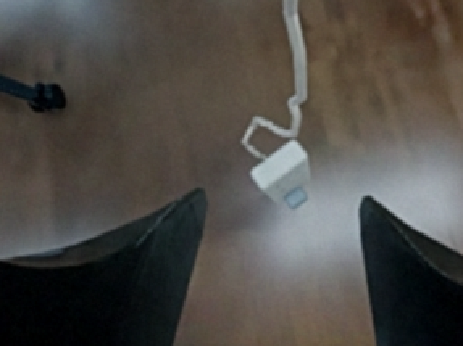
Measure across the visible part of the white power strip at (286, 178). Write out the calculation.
Real size ≈ 6.8 cm
Opposite edges: (266, 194), (307, 163)
Apparent size = √((307 − 266)² + (194 − 163)²) = 51 px
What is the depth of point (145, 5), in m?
0.882
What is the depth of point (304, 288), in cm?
70.7
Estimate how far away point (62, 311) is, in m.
0.064
